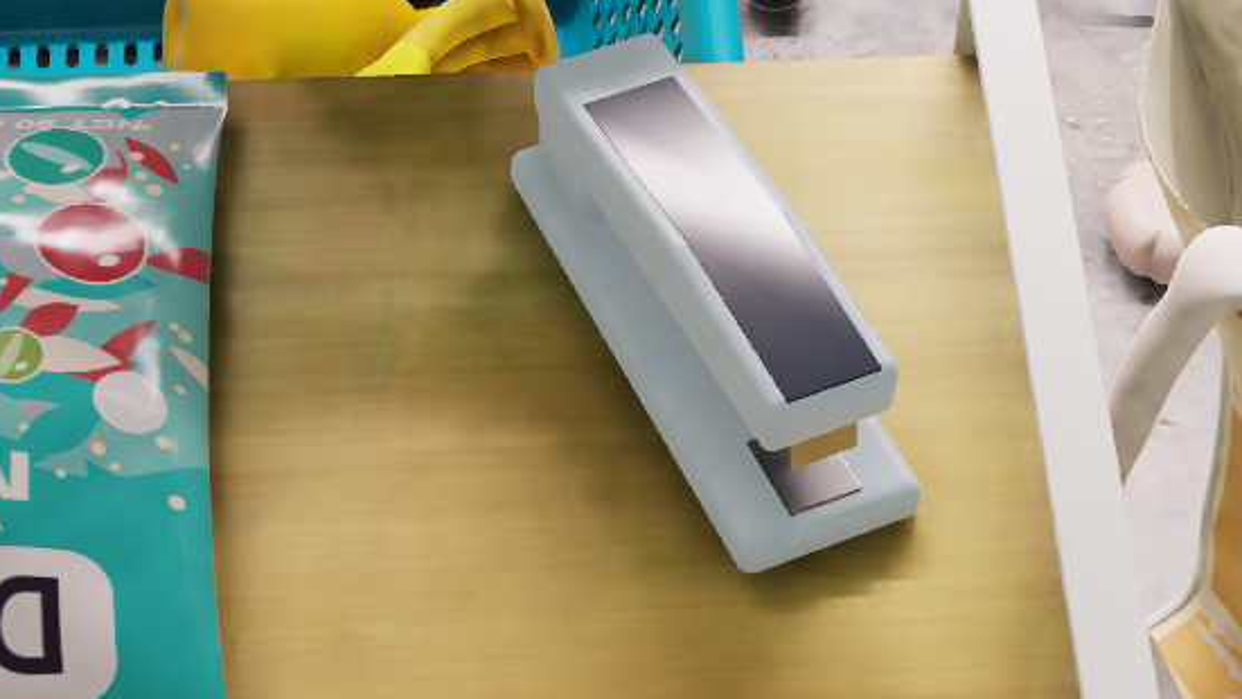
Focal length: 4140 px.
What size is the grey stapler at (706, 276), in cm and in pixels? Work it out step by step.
Actual span ≈ 10.6 cm
Opposite edges: (577, 55), (857, 534)
Span in the image = sqrt((857 - 577)^2 + (534 - 55)^2) = 555 px
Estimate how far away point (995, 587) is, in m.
0.735
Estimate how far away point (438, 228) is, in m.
0.782
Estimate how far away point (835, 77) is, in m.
0.814
